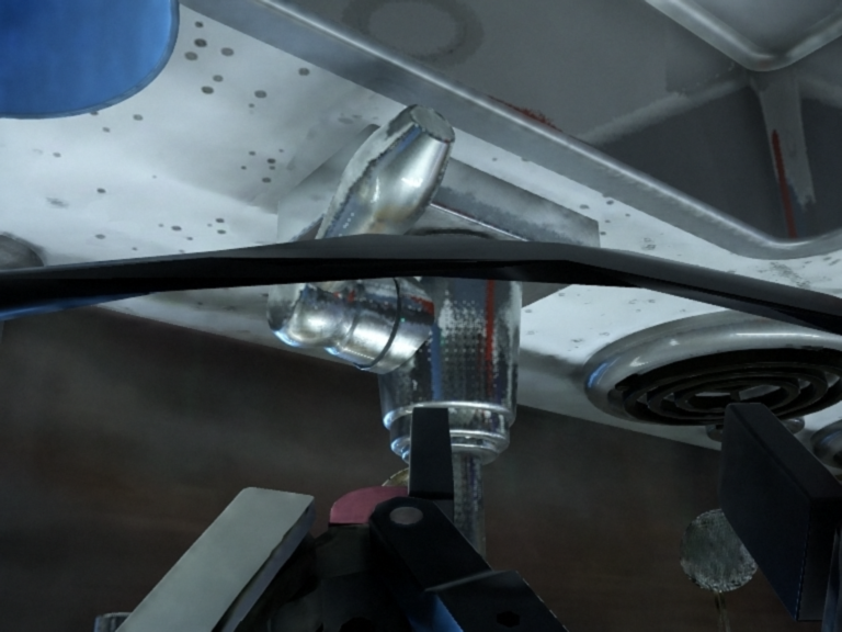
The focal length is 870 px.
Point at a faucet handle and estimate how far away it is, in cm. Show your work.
Pixel: (378, 176)
Edge pixels: (350, 160), (428, 205)
Size in pixels = sqrt((428 - 350)^2 + (205 - 160)^2) = 90 px
Physical size: about 2.1 cm
Distance from the camera = focal length * physical size / size in pixels = 870 * 2.1 / 90 = 20.3 cm
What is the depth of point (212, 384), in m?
0.355
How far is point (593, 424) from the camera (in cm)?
49.6
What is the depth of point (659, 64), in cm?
27.2
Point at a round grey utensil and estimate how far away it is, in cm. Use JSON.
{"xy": [725, 553], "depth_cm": 43.1}
